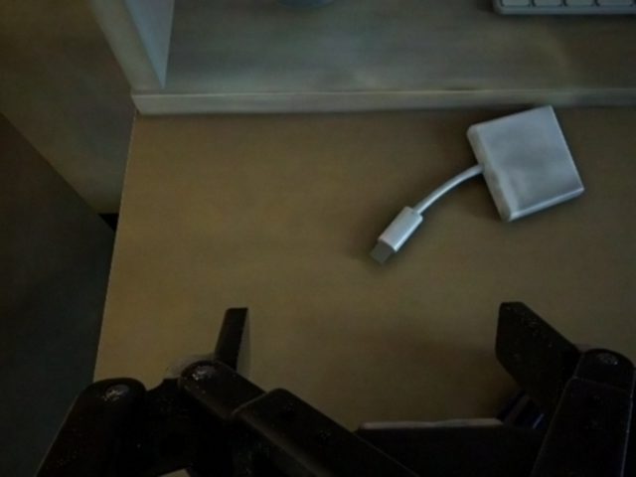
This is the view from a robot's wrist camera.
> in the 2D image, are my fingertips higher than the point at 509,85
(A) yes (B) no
(B)
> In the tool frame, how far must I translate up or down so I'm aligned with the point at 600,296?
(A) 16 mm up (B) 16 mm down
(B)
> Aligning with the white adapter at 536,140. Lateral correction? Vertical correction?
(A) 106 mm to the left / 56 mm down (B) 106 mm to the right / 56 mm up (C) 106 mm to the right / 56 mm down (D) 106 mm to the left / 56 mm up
(B)
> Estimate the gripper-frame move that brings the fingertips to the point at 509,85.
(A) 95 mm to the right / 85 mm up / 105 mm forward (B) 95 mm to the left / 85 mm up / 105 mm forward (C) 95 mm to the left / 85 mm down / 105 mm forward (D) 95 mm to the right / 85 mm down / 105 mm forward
(A)
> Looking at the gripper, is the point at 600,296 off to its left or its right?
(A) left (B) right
(B)
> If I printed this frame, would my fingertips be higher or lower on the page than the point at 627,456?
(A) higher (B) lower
(A)
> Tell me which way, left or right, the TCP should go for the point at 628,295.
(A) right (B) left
(A)
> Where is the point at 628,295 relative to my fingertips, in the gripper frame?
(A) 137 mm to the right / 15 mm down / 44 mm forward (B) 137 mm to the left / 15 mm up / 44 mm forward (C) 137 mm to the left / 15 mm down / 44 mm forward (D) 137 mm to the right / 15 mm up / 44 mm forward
(A)
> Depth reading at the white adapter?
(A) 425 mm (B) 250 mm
(B)
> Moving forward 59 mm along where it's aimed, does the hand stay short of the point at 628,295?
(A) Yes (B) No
(B)
